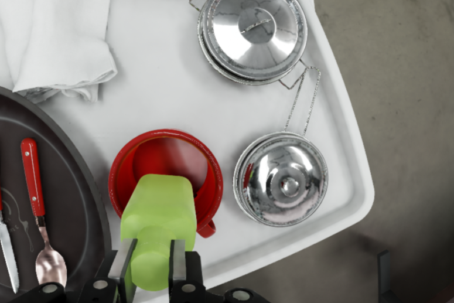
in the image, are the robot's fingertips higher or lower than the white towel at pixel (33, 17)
lower
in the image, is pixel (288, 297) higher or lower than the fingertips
lower
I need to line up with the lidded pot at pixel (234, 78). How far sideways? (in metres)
right: 0.058 metres
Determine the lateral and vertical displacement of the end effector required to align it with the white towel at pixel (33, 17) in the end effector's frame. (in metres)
left: 0.119 metres, up: 0.154 metres
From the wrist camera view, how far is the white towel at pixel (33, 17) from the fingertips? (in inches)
8.9 inches
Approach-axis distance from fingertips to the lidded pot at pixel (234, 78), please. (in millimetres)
136 millimetres
